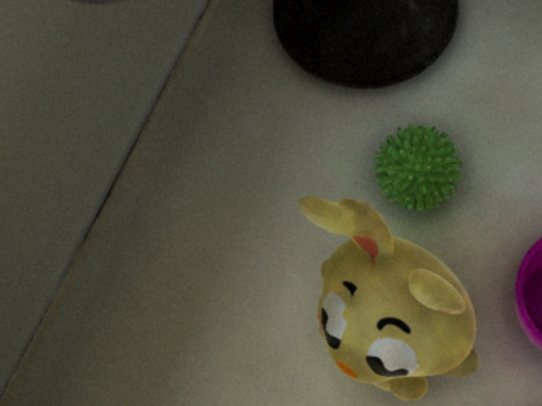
The green spiky ball at (404, 172) sits 37.7 cm from the camera.
Along the camera's viewing axis, the toy rabbit at (428, 315) is 28.7 cm out.
Ranking the point at (399, 324) and the point at (108, 317) by depth, the farther comes out as the point at (108, 317).
The distance between the lens and the point at (383, 234) is 28.3 cm.
Along the camera's viewing axis, the point at (257, 375) is 38.2 cm out.
Relative to the camera, the point at (347, 114) sits at a depth of 42.7 cm.
